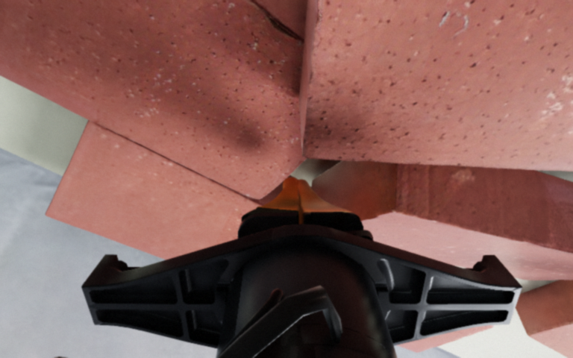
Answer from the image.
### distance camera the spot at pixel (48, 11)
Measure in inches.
6.8 inches

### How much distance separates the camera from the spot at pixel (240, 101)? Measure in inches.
8.1 inches

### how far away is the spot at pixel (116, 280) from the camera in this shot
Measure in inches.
5.2 inches

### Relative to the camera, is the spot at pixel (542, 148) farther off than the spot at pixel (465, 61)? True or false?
True

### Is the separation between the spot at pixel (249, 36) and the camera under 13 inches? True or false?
True

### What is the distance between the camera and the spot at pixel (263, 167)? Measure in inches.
9.6 inches

